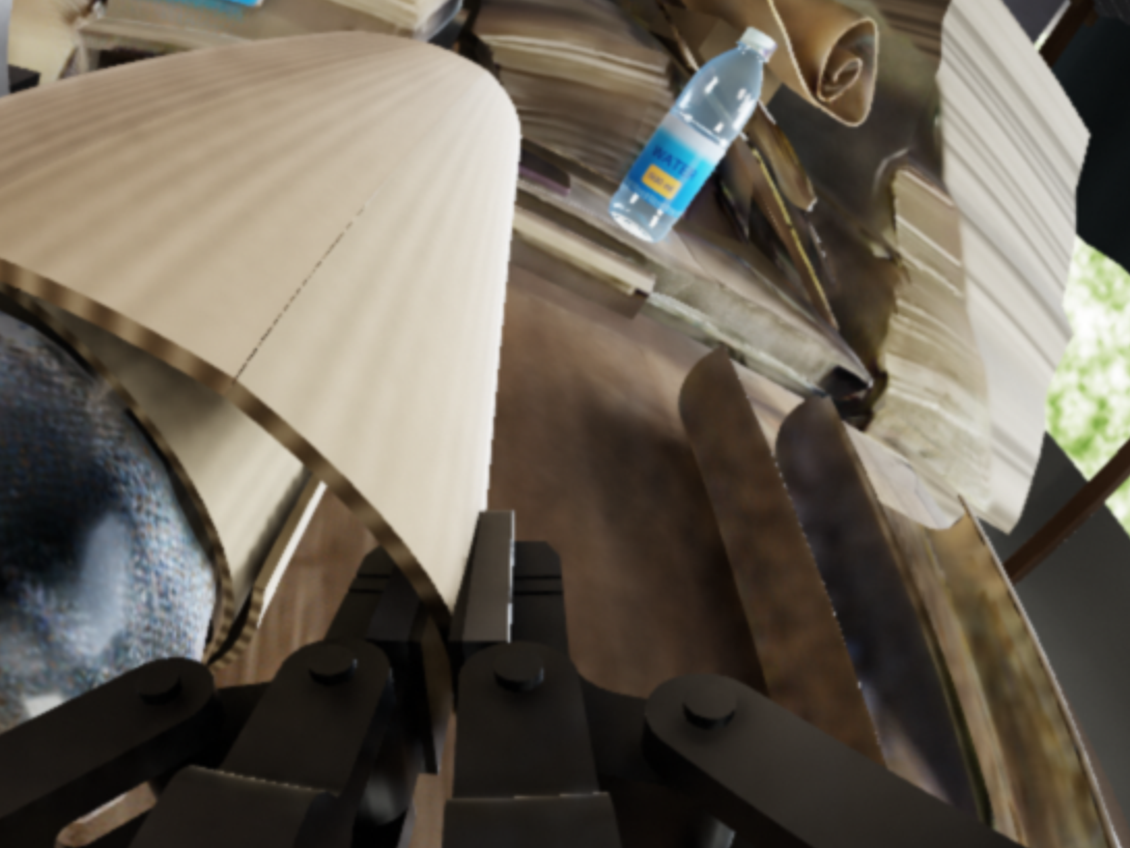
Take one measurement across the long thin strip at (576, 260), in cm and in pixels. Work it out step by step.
Physical size ~ 4.6 cm
Edge pixels: (564, 287), (587, 240)
Apparent size = sqrt((587 - 564)**2 + (287 - 240)**2) = 52 px
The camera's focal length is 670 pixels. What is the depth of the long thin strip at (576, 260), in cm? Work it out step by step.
Distance from the camera = focal length * physical size / apparent size = 670 * 4.6 / 52 = 59.3 cm
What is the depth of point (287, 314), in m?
0.07
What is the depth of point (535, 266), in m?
0.55
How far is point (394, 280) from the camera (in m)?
0.10
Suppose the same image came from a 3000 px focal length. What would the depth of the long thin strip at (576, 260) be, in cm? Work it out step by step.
Distance from the camera = focal length * physical size / apparent size = 3000 * 4.6 / 52 = 265.4 cm
